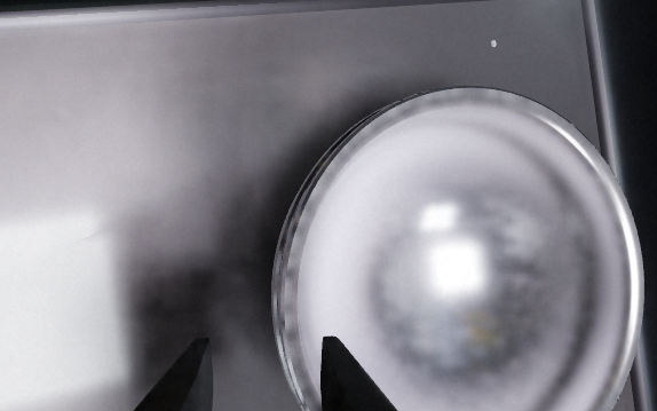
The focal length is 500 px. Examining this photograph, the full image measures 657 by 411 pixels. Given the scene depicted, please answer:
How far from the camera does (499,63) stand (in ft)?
0.745

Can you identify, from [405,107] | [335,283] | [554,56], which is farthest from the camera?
[554,56]

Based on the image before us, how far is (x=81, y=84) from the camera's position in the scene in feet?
0.540

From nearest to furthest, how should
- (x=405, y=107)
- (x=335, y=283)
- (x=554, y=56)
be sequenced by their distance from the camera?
1. (x=405, y=107)
2. (x=335, y=283)
3. (x=554, y=56)

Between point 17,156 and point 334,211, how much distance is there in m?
0.107

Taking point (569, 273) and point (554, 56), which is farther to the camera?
point (554, 56)

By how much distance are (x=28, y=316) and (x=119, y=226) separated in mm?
42

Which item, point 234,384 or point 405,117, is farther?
point 234,384

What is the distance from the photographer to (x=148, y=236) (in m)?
0.173

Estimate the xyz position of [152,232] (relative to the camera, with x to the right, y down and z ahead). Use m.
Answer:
(-0.063, 0.010, 0.174)

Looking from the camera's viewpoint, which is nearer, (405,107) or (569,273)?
(405,107)

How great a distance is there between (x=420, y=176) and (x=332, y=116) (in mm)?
43

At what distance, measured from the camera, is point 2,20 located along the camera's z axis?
0.508ft

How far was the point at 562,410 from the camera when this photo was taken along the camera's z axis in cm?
16.9

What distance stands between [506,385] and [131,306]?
0.134m

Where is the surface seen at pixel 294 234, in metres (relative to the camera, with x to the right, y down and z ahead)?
(-0.009, 0.007, 0.128)

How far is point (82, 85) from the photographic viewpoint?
165 millimetres

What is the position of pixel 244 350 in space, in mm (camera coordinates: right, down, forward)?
(-32, 54, 185)

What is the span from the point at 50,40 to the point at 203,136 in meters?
0.060

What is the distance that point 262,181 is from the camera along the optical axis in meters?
0.188

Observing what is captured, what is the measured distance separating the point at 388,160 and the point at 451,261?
0.175 ft

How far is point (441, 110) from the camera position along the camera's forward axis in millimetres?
151

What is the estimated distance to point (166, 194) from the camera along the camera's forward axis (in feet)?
0.576
